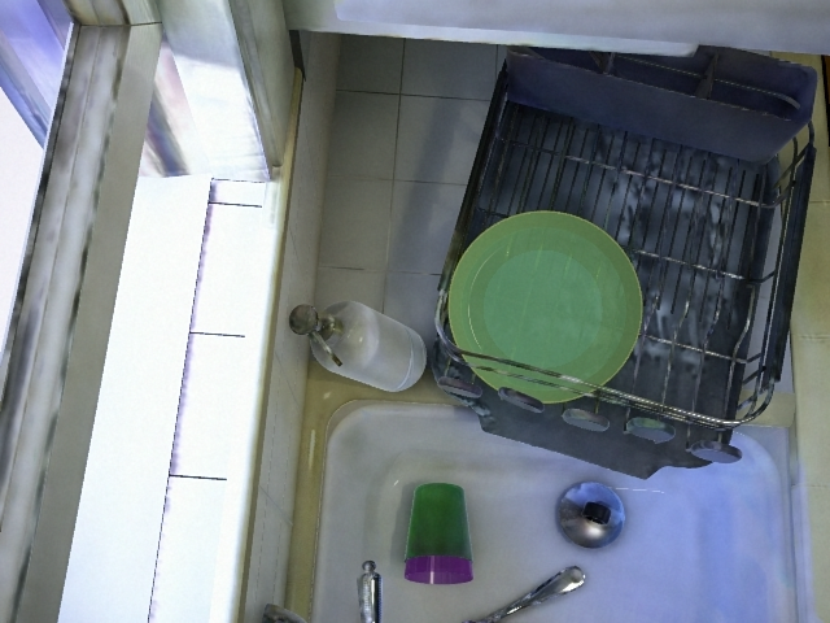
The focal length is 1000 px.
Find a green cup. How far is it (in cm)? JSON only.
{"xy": [448, 530], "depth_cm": 108.8}
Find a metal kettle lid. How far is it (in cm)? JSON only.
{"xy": [598, 504], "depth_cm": 112.2}
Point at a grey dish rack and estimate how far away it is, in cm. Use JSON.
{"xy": [682, 200], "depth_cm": 109.6}
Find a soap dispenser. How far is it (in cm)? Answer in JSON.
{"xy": [376, 347], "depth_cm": 90.7}
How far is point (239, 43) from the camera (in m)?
0.620
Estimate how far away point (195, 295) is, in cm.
77.1
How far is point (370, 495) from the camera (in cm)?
115.0
